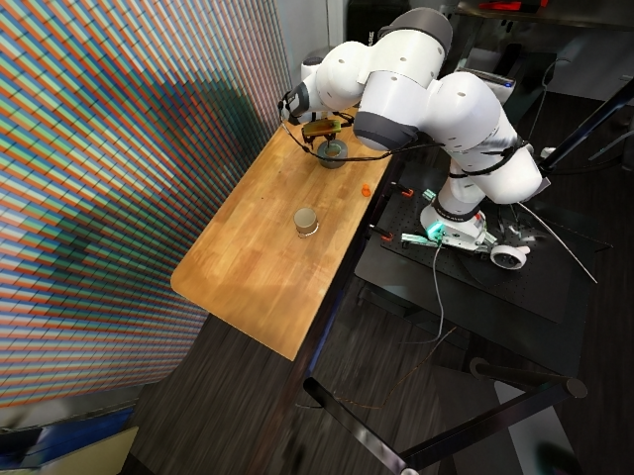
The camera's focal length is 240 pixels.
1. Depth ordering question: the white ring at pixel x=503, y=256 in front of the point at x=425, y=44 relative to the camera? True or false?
false
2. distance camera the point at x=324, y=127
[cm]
84.7 centimetres
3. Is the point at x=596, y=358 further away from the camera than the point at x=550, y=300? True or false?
true
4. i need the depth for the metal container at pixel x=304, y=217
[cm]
92.5 centimetres
